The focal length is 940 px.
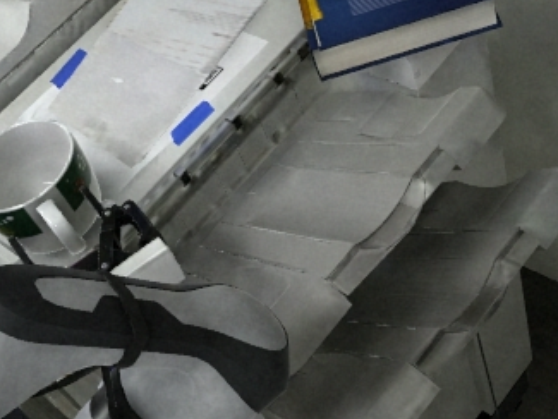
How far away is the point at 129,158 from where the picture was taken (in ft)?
3.290

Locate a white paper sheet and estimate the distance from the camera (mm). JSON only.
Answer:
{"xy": [194, 112], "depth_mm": 1022}

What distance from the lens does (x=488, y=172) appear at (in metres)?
1.250

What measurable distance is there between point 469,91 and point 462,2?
0.305ft

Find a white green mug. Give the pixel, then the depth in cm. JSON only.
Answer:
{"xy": [12, 174], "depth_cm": 98.2}

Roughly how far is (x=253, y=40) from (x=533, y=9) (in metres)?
0.452

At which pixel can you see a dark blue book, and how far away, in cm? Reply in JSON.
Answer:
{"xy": [416, 11], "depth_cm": 95.4}

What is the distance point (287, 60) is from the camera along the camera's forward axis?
3.522 feet

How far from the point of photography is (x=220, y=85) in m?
1.038

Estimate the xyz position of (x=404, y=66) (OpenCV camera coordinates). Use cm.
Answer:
(13.4, -15.4, 101.6)

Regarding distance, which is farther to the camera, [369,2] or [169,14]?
[169,14]

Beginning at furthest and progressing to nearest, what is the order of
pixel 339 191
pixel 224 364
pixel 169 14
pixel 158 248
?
1. pixel 169 14
2. pixel 339 191
3. pixel 158 248
4. pixel 224 364

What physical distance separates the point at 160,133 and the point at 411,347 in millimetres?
358

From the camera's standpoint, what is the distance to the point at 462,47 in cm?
107.3

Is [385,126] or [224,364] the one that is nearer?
[224,364]

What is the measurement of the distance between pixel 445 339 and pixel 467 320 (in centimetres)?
3.1

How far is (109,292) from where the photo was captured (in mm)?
567

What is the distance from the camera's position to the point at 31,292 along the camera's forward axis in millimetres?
520

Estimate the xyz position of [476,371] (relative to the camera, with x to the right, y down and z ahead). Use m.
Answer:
(0.317, 0.261, 1.532)

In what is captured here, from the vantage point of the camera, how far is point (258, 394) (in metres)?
0.632
